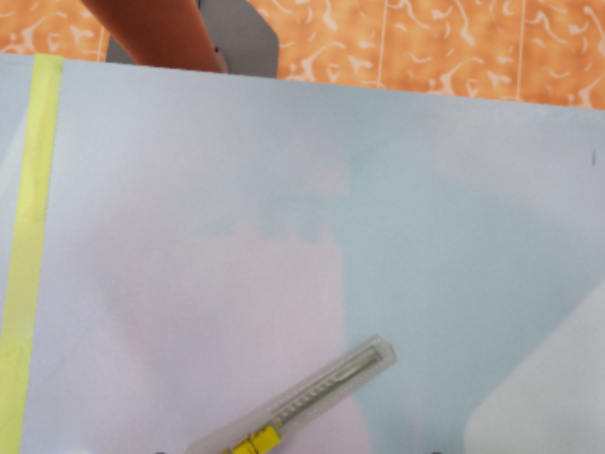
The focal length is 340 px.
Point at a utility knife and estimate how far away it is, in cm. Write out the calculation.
Pixel: (255, 437)
Edge pixels: (278, 396), (299, 430)
Size in the image = √((299 - 278)² + (430 - 396)²) = 40 px
True size ≈ 2.1 cm
Distance = focal length · true size / size in the image = 340 · 2.1 / 40 = 17.9 cm
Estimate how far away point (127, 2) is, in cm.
51.0
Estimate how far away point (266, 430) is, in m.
0.19
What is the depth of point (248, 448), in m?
0.18
